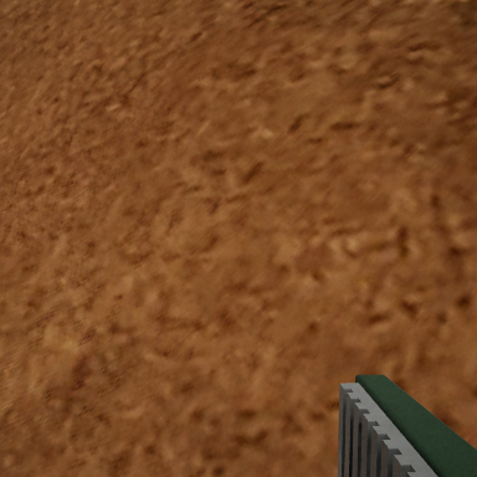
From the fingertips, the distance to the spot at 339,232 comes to 8 centimeters.
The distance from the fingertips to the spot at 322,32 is 15 centimeters.
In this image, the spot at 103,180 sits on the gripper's left.
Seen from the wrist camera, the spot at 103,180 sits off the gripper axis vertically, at 4 centimeters up.
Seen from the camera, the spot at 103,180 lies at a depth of 21 centimeters.
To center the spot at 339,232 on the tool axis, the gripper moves 4 centimeters right and 3 centimeters up.
